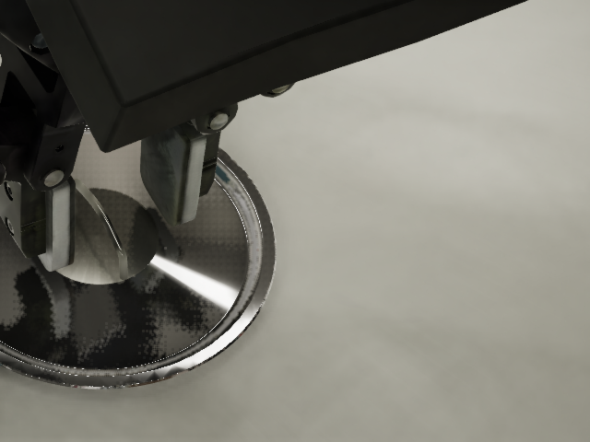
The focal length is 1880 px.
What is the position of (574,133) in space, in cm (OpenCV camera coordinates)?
(8.5, -2.7, 57.2)

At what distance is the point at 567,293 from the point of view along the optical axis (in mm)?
532

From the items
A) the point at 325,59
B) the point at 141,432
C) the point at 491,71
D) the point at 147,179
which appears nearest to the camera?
the point at 325,59

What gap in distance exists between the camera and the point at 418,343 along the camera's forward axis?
514 mm

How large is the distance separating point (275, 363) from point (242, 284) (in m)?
0.027

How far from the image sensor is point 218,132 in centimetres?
49.7

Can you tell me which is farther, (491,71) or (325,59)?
(491,71)

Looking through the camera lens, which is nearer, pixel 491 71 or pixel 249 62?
pixel 249 62

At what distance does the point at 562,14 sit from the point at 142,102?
31.9cm

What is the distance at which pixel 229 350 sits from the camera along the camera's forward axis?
50.4 centimetres

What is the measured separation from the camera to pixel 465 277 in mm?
531

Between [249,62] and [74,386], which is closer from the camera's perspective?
[249,62]

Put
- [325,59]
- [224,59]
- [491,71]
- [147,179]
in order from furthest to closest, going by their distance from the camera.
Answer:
[491,71]
[147,179]
[325,59]
[224,59]

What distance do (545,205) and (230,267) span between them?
0.323 feet

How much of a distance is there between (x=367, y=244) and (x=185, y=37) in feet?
0.740

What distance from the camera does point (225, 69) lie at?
317 millimetres

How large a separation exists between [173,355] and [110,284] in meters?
0.027

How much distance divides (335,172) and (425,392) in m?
0.079

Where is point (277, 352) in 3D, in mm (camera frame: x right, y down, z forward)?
(-5, 35, 506)

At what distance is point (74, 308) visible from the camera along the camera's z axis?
502mm

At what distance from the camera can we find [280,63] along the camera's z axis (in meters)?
0.329

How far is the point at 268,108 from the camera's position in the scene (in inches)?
22.13

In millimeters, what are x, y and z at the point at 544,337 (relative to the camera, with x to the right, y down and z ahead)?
(69, 32, 521)
